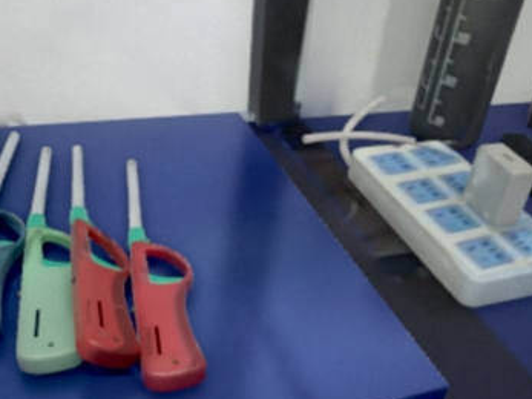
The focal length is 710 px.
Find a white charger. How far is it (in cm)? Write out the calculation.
Pixel: (509, 191)
Edges: (485, 219), (511, 150)
Apparent size = sqrt((511 - 485)^2 + (219 - 150)^2) = 74 px
True size ≈ 6.4 cm
Depth = focal length * true size / apparent size = 710 * 6.4 / 74 = 61.4 cm
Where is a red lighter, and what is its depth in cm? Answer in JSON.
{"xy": [100, 321], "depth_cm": 42.5}
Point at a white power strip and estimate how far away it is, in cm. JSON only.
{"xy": [479, 269], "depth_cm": 56.1}
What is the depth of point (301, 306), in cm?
50.9
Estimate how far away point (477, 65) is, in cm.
73.0
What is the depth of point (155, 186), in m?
0.61
